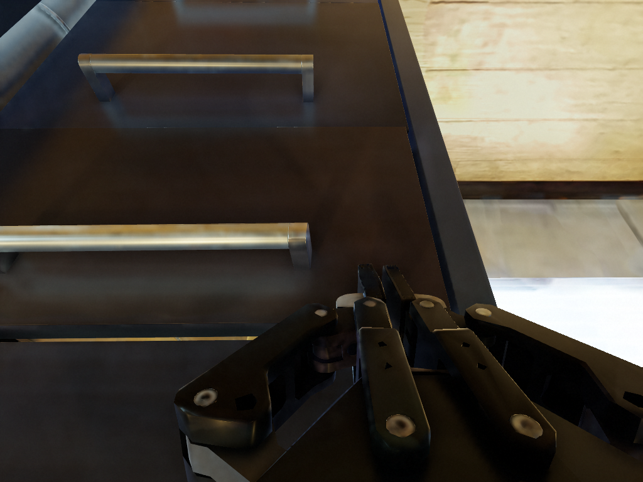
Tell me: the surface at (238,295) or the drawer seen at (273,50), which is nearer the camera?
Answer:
surface at (238,295)
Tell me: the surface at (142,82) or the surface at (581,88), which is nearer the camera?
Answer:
surface at (142,82)
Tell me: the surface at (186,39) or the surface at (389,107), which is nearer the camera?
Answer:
surface at (389,107)
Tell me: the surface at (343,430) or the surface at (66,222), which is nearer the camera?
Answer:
surface at (343,430)
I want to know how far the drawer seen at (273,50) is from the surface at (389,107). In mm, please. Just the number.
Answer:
131
